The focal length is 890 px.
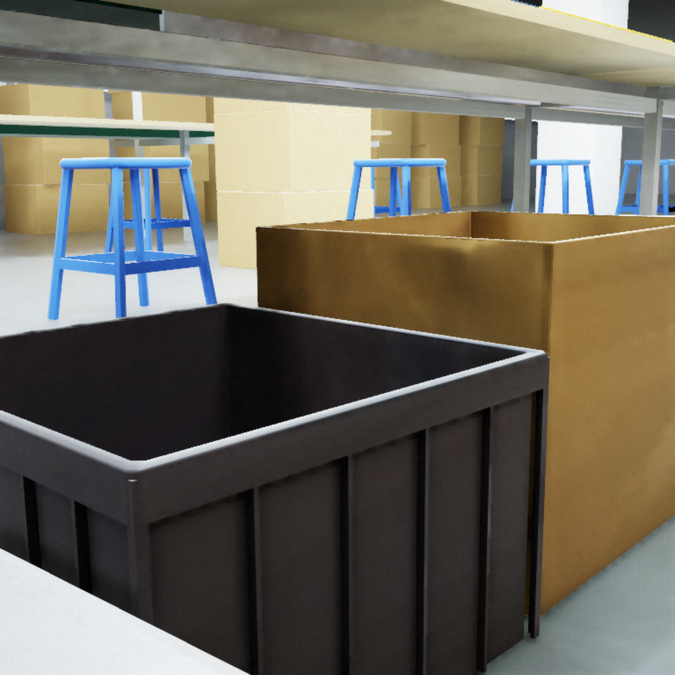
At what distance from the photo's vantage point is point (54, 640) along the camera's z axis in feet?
1.113

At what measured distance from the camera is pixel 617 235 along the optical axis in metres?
0.885

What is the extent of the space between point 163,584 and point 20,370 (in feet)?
1.448

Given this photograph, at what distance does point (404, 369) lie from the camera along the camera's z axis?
0.876 meters

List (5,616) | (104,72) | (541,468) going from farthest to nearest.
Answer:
1. (104,72)
2. (541,468)
3. (5,616)

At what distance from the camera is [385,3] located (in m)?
1.248

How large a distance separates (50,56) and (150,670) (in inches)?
57.12

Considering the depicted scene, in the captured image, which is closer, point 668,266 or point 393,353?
point 393,353

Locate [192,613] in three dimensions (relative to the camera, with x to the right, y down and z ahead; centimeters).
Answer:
(-8.6, 16.3, 52.7)

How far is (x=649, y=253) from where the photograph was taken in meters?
0.950

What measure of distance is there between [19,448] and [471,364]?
0.416 meters

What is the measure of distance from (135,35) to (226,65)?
0.168 m

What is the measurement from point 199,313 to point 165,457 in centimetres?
54.4

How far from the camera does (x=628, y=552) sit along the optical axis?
100.5 cm

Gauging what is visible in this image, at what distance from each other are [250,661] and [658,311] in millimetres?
633

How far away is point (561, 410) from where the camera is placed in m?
0.838

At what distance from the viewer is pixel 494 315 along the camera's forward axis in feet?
2.746

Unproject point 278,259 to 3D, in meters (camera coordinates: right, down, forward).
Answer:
(-0.068, -0.089, 1.018)

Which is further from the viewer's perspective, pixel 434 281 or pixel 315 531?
pixel 434 281

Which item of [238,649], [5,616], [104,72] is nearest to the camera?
[5,616]

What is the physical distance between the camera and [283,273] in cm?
101.6

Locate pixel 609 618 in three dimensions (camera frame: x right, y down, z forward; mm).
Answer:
(262, 271, 859)

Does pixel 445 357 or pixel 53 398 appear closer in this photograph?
pixel 445 357
